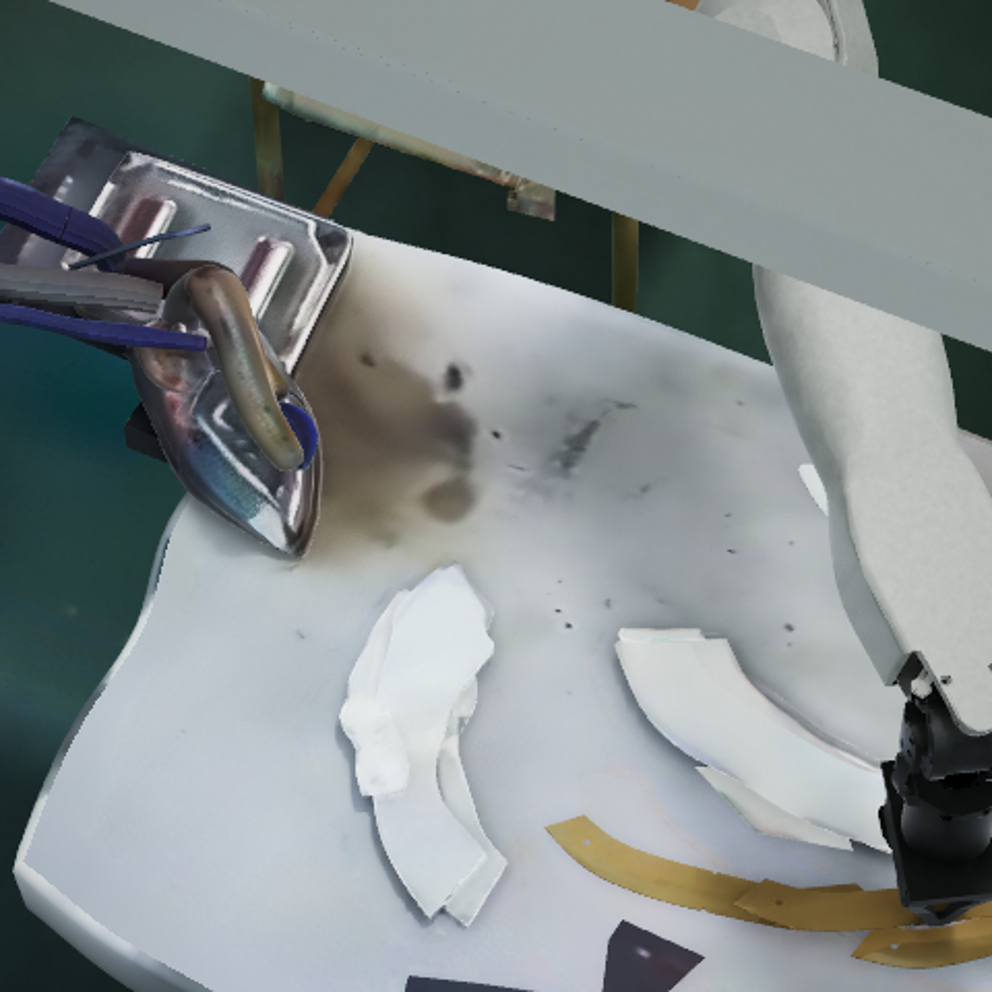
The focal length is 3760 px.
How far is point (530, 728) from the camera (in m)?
2.525
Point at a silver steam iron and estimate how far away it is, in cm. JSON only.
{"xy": [267, 439], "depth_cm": 250.3}
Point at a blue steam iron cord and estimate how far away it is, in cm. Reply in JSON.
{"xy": [122, 333], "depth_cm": 254.1}
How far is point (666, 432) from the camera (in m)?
2.662
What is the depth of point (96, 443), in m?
3.607
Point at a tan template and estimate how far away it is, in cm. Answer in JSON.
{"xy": [860, 906], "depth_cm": 243.0}
